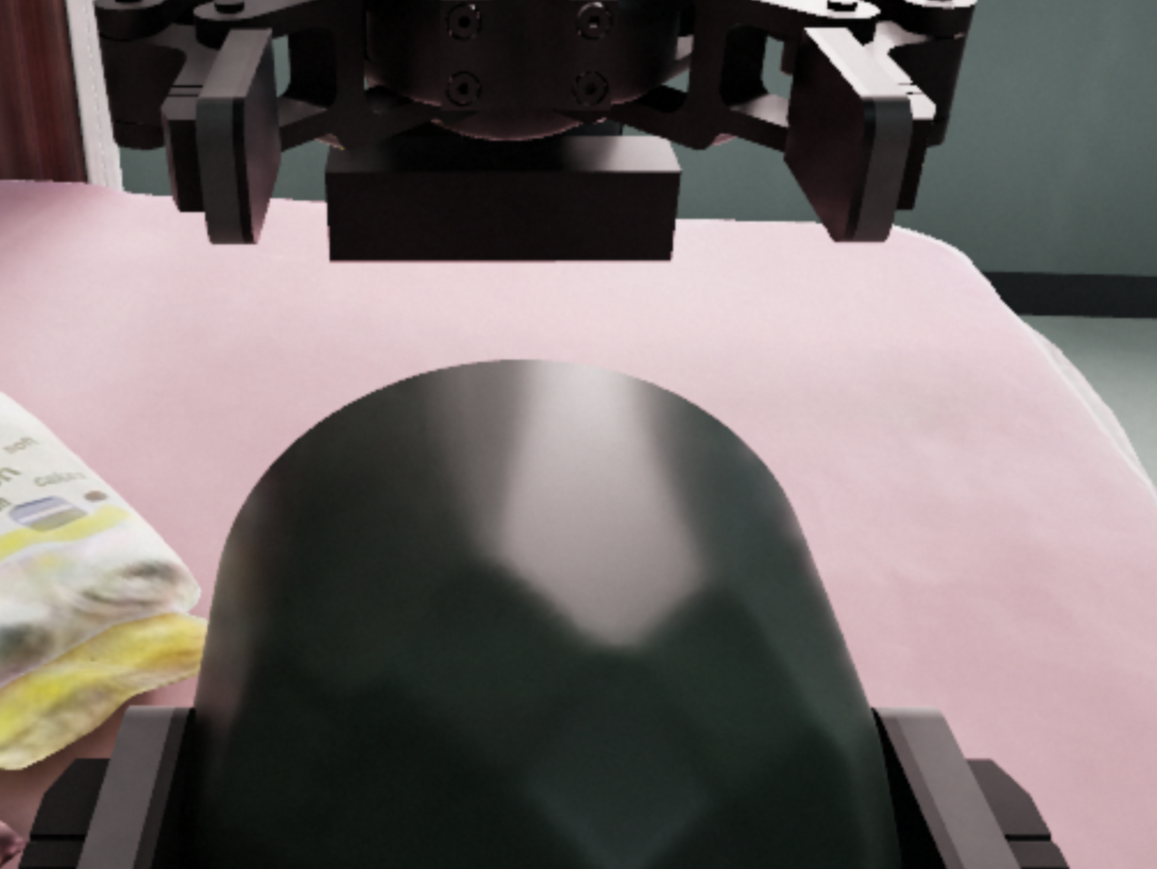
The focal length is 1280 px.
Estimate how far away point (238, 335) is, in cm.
65.4
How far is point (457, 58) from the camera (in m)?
0.229
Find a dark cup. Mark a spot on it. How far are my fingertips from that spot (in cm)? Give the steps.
Where the fingertips would meet: pixel (527, 761), depth ≈ 14.2 cm
Dark cup: pixel (498, 669), depth ≈ 10.7 cm
Forward = object depth - fingertip depth = 10.7 - 14.2 = -3.5 cm
Right of the fingertips ≈ -0.5 cm
Down from the fingertips ≈ -1.6 cm
Straight-line distance = √(forward² + right² + down²) = √((-3.5)² + (-0.5)² + (-1.6)²) = 3.9 cm
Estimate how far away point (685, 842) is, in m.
0.100
